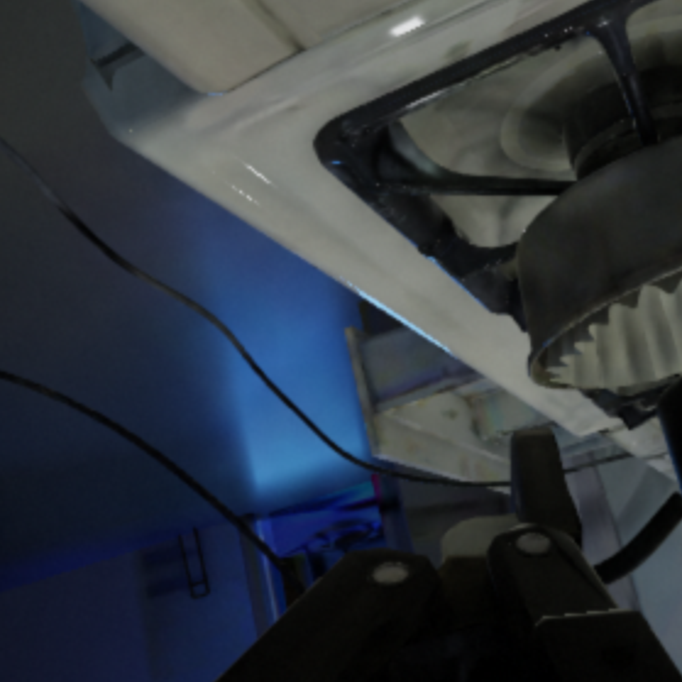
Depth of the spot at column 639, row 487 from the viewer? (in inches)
66.1
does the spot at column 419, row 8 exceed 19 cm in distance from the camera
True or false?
true
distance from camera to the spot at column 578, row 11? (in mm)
331
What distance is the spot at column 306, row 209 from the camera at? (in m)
0.423
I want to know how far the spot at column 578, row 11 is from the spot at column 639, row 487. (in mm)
1466
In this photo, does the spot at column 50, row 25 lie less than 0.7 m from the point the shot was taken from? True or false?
false
